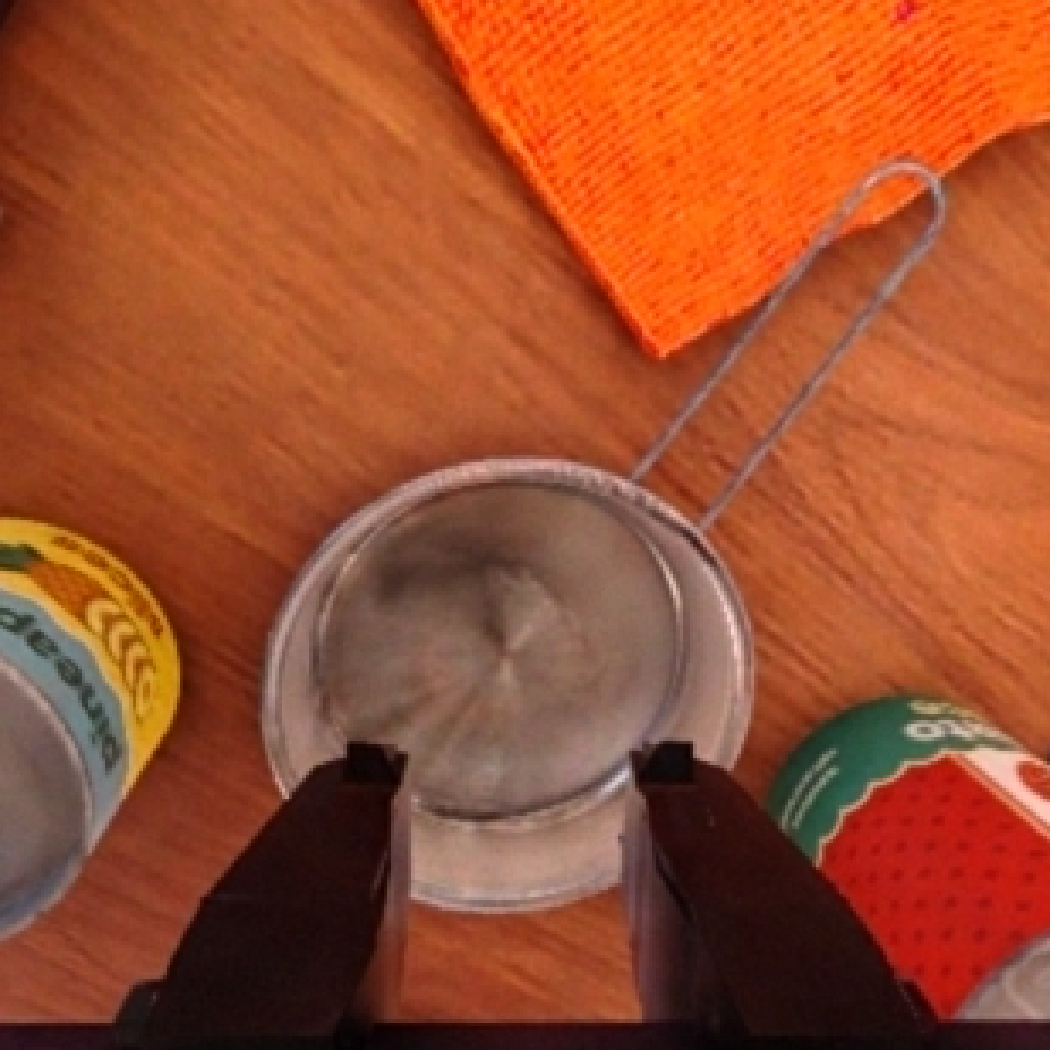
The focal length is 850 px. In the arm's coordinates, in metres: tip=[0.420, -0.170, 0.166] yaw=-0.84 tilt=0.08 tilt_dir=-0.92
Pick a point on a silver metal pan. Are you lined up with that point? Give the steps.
Silver metal pan: at (508, 715)
Going straight down, the gripper lands at: (479, 614)
Gap right in the picture ≈ 0.007 m
Gap up in the picture ≈ -0.025 m
Picture right, in the arm's axes = (cos(yaw), sin(yaw)) = (cos(-0.84), sin(-0.84)) = (0.667, -0.745)
Picture up, in the arm's axes = (-sin(yaw), cos(yaw)) = (0.745, 0.667)
Move = gap right * picture right + gap up * picture up = 0.007 * (0.667, -0.745) + (-0.025) * (0.745, 0.667) = (-0.014, -0.022) m
Goal = tip + move = (0.420, -0.170) + (-0.014, -0.022) = (0.406, -0.192) m
Length of the move = sqrt((-0.014)^2 + (-0.022)^2) = 0.026 m
Lined up (within 0.02 m)? 0.026 >= 0.02, so no
